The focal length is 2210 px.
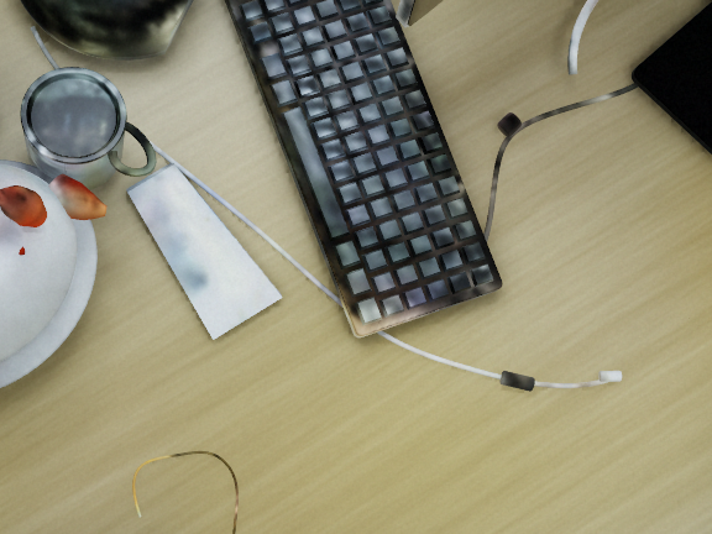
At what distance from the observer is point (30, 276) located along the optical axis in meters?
1.611

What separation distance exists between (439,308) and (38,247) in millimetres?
359

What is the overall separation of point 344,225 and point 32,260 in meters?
0.296

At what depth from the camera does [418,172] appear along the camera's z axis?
1.811 meters

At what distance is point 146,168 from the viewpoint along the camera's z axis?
1.685 meters

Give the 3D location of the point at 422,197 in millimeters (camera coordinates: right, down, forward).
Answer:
(54, -57, 1808)

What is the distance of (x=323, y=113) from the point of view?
1811 millimetres

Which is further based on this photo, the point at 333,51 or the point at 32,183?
the point at 333,51

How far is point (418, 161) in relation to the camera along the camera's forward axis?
1.819 metres

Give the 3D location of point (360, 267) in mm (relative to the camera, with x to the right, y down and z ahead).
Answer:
(4, 0, 1800)

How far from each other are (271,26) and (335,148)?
4.54 inches

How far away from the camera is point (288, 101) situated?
1.808m

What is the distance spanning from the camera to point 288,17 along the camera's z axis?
1816 millimetres

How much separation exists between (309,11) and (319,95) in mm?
70

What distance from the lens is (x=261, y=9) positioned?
181.8 cm

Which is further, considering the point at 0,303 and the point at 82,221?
the point at 82,221

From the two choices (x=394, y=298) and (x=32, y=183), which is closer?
(x=32, y=183)
